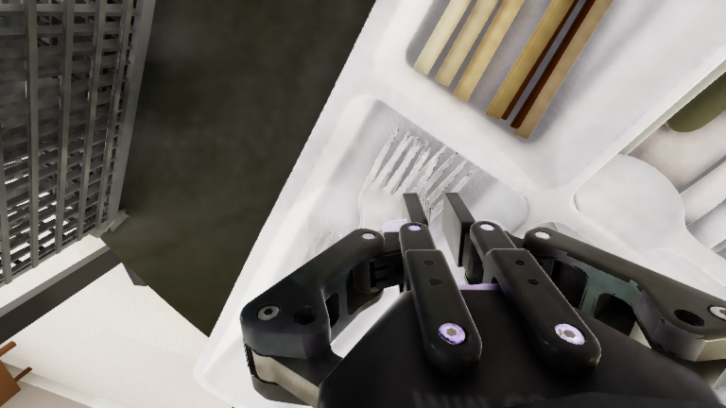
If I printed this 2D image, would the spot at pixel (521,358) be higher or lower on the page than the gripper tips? The spot at pixel (521,358) is lower in the 2D image.
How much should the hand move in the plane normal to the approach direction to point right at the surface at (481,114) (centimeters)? To center the surface at (481,114) on the tool axis, the gripper moves 2.3 centimeters to the right and 4.7 centimeters up.
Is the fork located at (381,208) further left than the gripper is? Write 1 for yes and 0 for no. 1
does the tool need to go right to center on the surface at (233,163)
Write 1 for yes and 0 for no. 0
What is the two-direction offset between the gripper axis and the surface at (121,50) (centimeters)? The gripper should go 15.9 centimeters to the left and 7.6 centimeters up.
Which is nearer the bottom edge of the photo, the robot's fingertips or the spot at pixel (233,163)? The robot's fingertips are nearer the bottom of the photo than the spot at pixel (233,163).
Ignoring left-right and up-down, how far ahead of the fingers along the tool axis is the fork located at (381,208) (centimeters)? Looks like 2.0 centimeters.
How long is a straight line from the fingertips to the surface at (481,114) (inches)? 2.1 inches away.
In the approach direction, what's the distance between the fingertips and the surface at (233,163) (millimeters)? 50 millimeters more.
